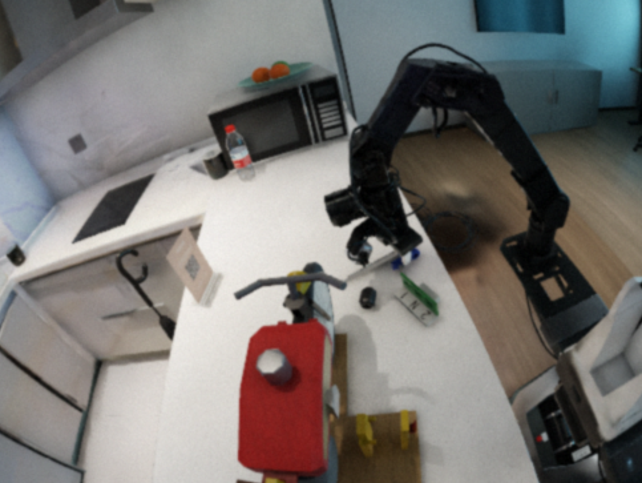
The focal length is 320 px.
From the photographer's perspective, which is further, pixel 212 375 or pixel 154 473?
pixel 212 375

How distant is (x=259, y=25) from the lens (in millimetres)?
1236

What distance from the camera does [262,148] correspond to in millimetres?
1163

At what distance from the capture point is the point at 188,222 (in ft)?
3.448

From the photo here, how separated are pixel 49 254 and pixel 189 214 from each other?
83.8 cm

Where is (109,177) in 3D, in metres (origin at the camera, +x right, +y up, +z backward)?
(-1.233, 0.377, -1.588)

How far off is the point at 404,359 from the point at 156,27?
1.639 m

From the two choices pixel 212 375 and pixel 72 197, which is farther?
pixel 72 197

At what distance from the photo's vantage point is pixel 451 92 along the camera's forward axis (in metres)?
0.411

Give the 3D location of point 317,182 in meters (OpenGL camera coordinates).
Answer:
(-0.012, 0.183, -1.003)

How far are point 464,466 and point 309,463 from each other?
10.78 inches

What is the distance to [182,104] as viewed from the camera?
4.653 ft

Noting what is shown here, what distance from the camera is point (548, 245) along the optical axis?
22.43 inches

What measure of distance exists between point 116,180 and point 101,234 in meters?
0.631

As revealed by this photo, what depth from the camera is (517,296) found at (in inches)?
57.30

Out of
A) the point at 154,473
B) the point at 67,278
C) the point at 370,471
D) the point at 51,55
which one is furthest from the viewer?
the point at 67,278

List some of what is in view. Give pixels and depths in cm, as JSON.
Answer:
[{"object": "black umbrella", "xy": [166, 322], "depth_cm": 116.5}, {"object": "card sign", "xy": [200, 280], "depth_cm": 71.2}, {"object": "clear water bottle", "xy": [237, 149], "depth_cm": 103.6}]

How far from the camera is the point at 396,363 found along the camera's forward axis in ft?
1.646
